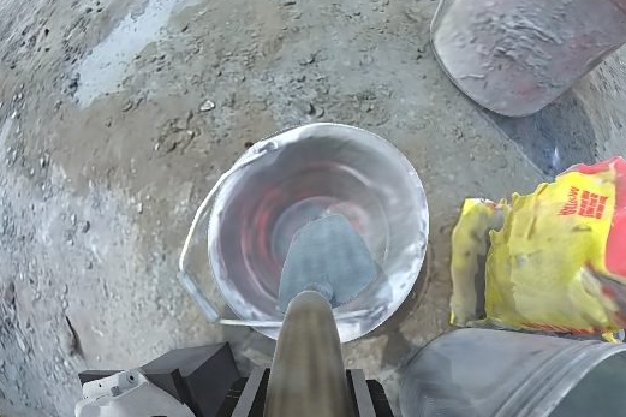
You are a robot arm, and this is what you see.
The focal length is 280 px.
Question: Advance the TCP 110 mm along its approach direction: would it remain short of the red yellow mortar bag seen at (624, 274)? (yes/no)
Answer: no

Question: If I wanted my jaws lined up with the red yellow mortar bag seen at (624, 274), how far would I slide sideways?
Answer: right by 294 mm

